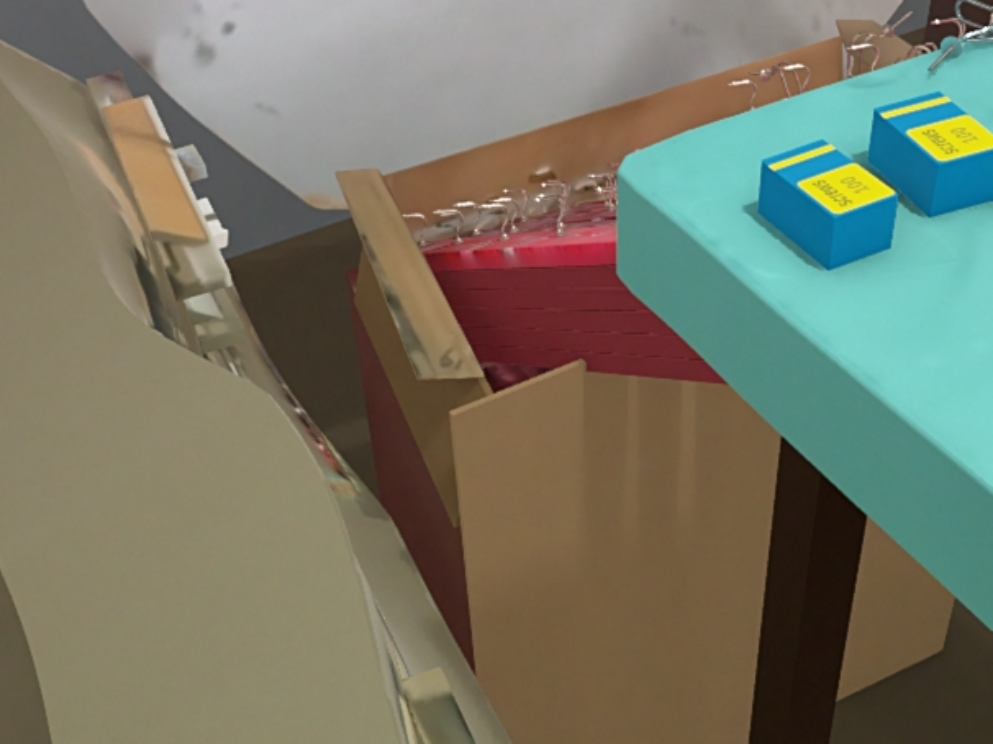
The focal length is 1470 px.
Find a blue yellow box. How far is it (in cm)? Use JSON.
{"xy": [825, 186], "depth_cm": 69.2}
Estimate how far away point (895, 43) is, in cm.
147.4
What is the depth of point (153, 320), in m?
1.215
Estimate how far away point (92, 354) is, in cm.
101.0
